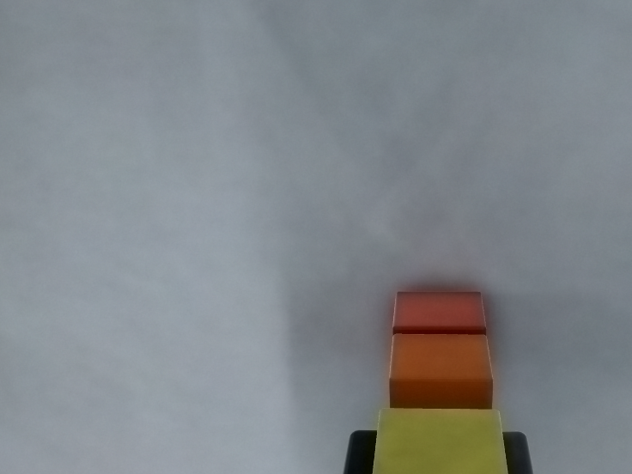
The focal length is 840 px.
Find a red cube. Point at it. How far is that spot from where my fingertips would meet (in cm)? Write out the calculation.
Where the fingertips would meet: at (438, 467), depth ≈ 18.0 cm
Red cube: at (426, 318), depth ≈ 23.3 cm
Ahead = object depth − fingertip depth = 23.3 − 18.0 = 5.3 cm
Right of the fingertips ≈ -0.3 cm
Down from the fingertips ≈ -2.8 cm
Straight-line distance = √(ahead² + right² + down²) = √(5.3² + (-0.3)² + (-2.8)²) = 6.0 cm
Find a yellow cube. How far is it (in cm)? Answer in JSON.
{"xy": [434, 456], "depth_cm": 16.2}
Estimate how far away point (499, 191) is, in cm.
24.1
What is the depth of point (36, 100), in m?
0.232
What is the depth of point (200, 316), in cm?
25.5
